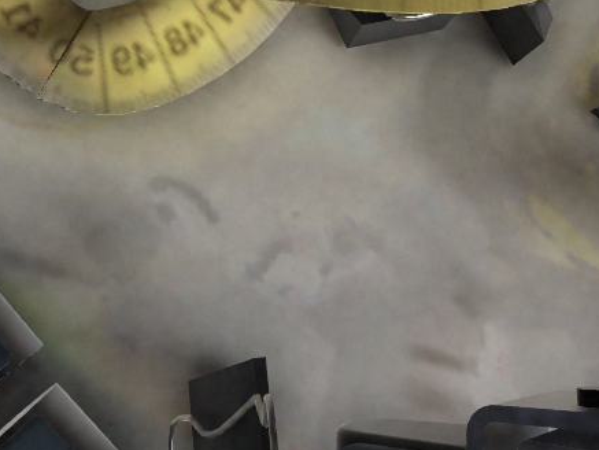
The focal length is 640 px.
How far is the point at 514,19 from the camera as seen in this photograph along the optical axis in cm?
13.4

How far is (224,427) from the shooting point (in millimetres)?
102

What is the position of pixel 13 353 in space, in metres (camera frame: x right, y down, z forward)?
(-0.042, 0.019, 0.090)

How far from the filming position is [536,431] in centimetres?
8.7

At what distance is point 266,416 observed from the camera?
0.09m

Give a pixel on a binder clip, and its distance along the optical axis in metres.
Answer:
[224,398], 0.104 metres

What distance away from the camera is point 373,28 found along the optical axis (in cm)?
12.5

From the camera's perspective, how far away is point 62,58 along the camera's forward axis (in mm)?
102

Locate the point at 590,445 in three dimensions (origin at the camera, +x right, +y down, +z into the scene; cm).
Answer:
(3.1, 2.4, 7.0)

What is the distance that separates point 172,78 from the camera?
0.358 feet

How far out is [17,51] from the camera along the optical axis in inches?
3.99
